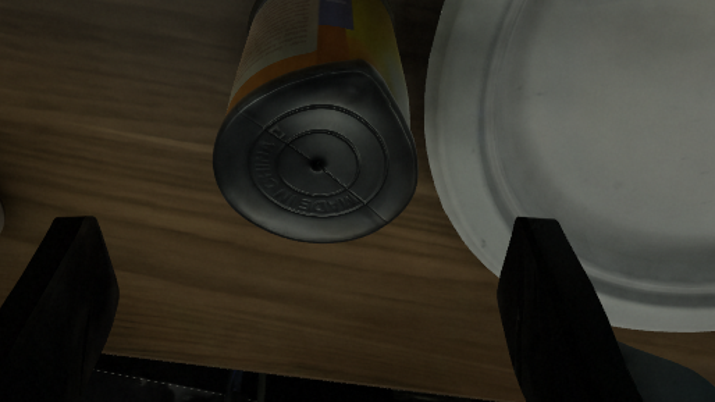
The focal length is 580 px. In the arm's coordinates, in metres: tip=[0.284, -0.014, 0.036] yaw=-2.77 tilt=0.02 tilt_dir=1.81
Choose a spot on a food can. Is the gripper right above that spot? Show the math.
Food can: at (337, 131)
Where the gripper would land: (313, 171)
Error right in the image ≈ 0.005 m
Error up in the image ≈ 0.011 m
Image right, in the arm's axes = (cos(yaw), sin(yaw)) = (cos(-2.77), sin(-2.77)) = (-0.932, -0.363)
Image up, in the arm's axes = (-sin(yaw), cos(yaw)) = (0.363, -0.932)
Move = error right × image right + error up × image up = 0.005 × (-0.932, -0.363) + 0.011 × (0.363, -0.932) = (-0.001, -0.012) m
Goal = tip + move = (0.284, -0.014) + (-0.001, -0.012) = (0.283, -0.026) m
Length of the move = √((-0.001)² + (-0.012)²) = 0.012 m
Lined up (within 0.02 m)? 0.012 < 0.02, so yes
